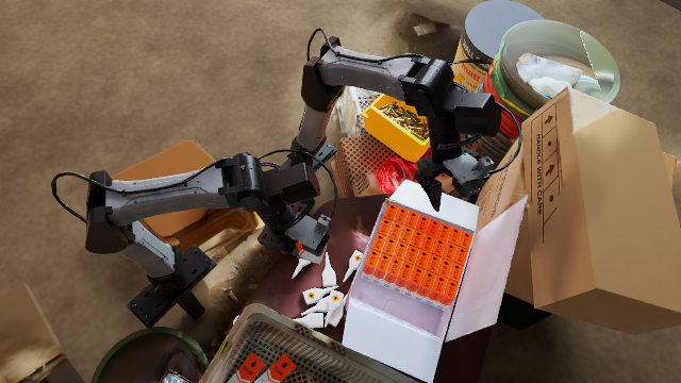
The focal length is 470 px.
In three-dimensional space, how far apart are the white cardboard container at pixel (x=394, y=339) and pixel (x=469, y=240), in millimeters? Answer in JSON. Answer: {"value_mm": 275}
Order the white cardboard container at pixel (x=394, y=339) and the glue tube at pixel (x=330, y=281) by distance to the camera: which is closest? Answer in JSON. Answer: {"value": "white cardboard container"}
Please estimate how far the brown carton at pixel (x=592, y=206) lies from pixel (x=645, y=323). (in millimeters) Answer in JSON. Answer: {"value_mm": 229}
